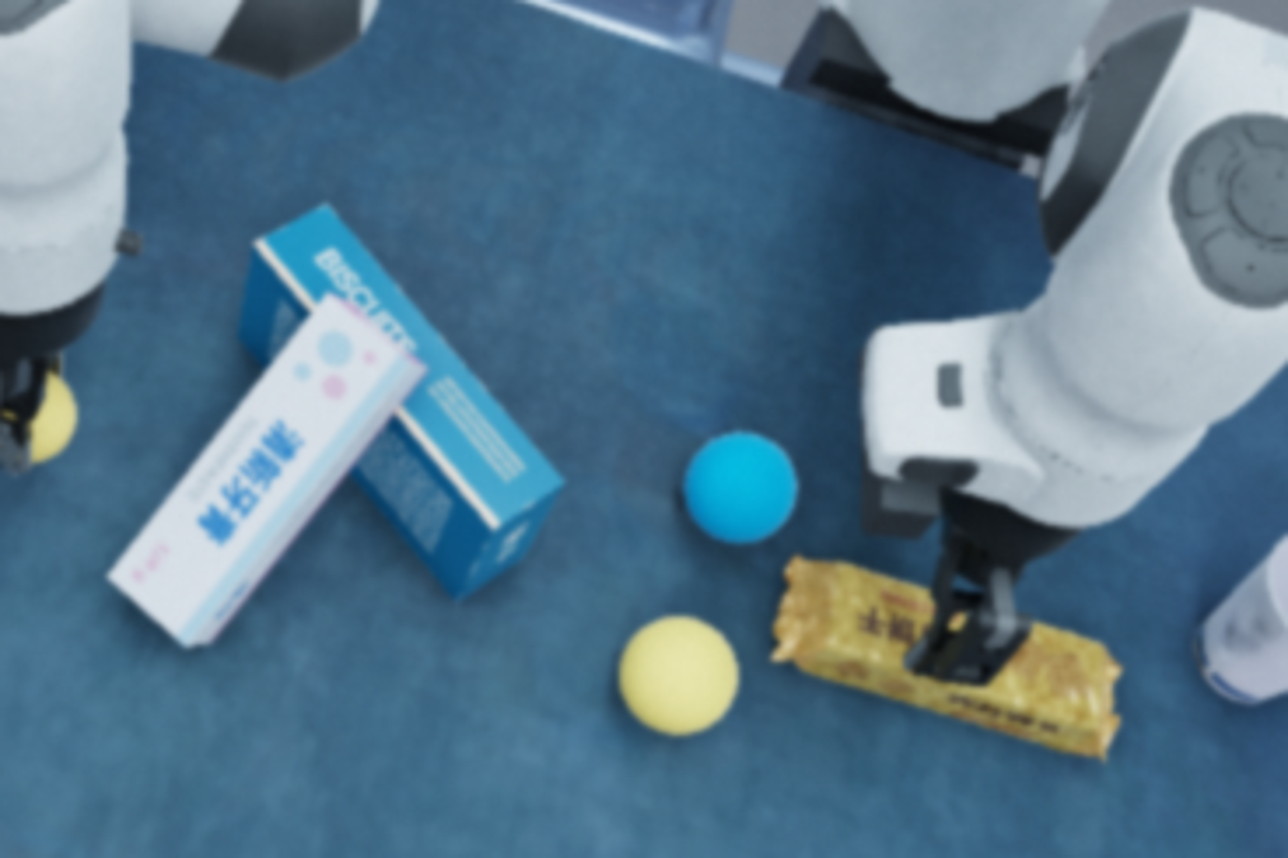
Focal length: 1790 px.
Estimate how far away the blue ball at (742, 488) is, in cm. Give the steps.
Real span ≈ 6.1 cm
Opposite edges: (686, 488), (797, 488)
Span in pixels = 797 - 686 = 111 px
Depth = focal length × real span / span in pixels = 1790 × 6.1 / 111 = 98.4 cm
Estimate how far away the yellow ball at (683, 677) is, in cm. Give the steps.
Real span ≈ 6.1 cm
Opposite edges: (626, 649), (731, 702)
Span in pixels = √((731 - 626)² + (702 - 649)²) = 118 px
Depth = focal length × real span / span in pixels = 1790 × 6.1 / 118 = 92.5 cm
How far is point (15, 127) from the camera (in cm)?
62.0
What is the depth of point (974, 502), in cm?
78.5
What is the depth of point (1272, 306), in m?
0.616
